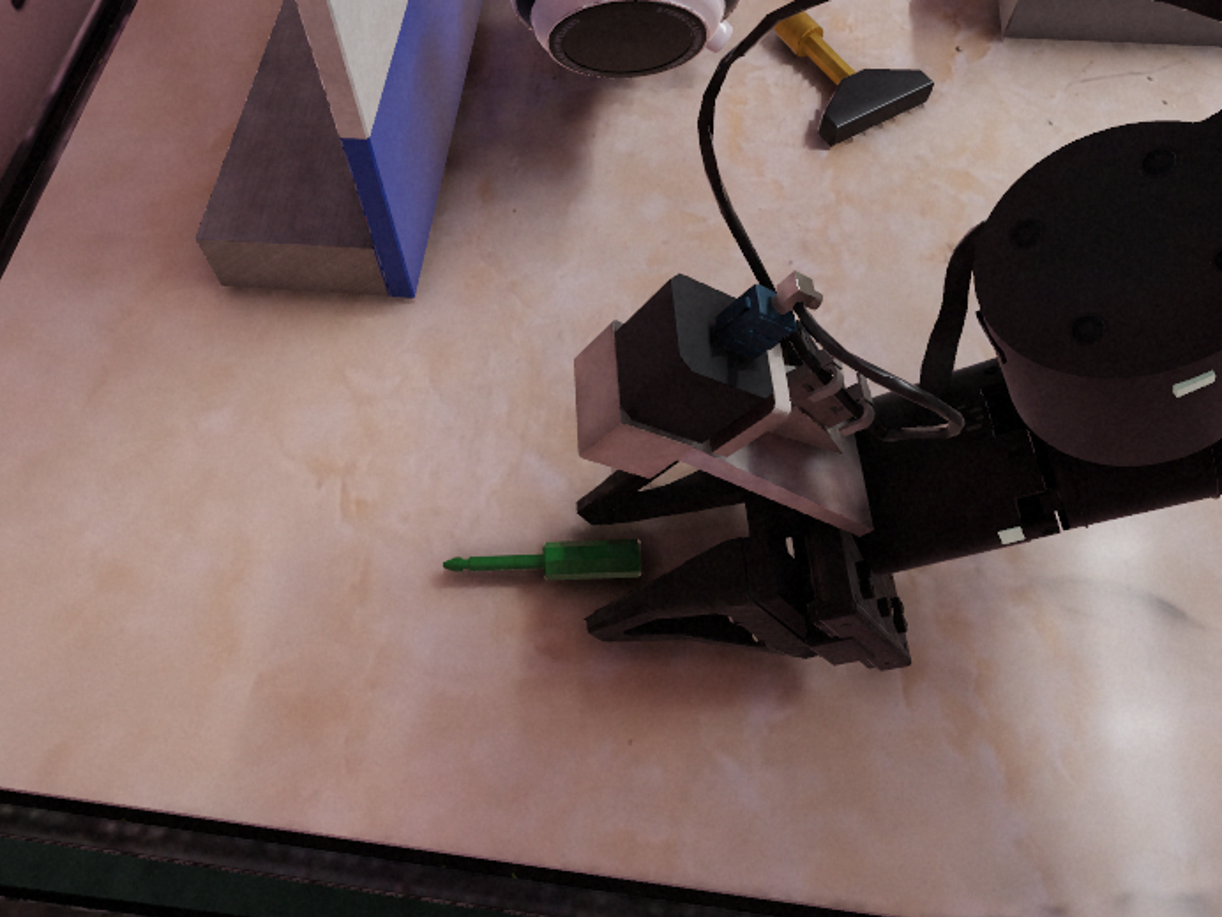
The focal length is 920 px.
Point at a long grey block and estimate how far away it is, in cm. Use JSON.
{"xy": [315, 170], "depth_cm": 42.8}
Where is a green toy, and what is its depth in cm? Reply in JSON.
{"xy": [618, 566], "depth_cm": 35.6}
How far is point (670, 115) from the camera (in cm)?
47.8
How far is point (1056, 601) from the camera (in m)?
0.35
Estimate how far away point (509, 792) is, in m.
0.33
